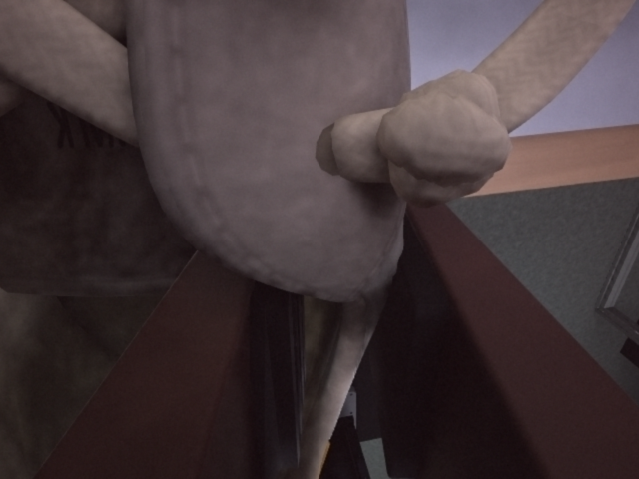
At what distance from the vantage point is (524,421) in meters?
0.021

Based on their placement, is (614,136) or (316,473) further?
(614,136)

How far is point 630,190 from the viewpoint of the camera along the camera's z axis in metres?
1.190

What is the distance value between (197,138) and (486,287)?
0.026m

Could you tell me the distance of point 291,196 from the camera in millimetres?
24

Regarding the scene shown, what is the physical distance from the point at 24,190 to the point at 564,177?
499mm

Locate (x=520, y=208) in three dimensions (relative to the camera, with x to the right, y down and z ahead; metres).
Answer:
(0.608, -0.095, 1.141)

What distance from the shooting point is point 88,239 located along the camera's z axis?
0.127ft

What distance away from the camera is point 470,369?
2.7 centimetres

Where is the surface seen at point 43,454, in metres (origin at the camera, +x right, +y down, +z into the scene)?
(-0.043, 0.034, 0.058)

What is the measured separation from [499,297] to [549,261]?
1459 millimetres

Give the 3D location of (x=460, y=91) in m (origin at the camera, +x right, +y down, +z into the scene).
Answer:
(0.008, -0.009, 0.022)

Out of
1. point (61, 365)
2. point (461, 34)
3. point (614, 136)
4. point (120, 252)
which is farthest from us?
point (614, 136)

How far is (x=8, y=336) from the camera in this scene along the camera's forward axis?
0.207ft

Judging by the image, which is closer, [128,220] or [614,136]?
[128,220]

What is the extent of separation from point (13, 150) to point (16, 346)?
0.047 metres

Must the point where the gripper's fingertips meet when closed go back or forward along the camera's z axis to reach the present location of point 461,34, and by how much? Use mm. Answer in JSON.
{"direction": "forward", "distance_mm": 244}

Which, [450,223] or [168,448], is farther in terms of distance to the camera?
[450,223]

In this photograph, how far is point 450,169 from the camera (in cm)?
2.2

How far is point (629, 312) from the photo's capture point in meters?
1.492

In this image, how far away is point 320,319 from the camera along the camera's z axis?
2.80 inches

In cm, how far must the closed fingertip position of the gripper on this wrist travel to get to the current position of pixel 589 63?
40.3

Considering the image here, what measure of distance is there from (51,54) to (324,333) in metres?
0.054

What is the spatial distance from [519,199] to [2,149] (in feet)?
4.138

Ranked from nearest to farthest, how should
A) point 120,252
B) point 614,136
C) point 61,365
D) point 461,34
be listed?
1. point 120,252
2. point 61,365
3. point 461,34
4. point 614,136

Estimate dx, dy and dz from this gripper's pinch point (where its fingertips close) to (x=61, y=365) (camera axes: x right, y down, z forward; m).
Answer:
(-0.054, 0.025, 0.005)

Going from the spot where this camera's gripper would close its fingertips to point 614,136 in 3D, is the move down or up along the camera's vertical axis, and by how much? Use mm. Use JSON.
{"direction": "up", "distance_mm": 112}
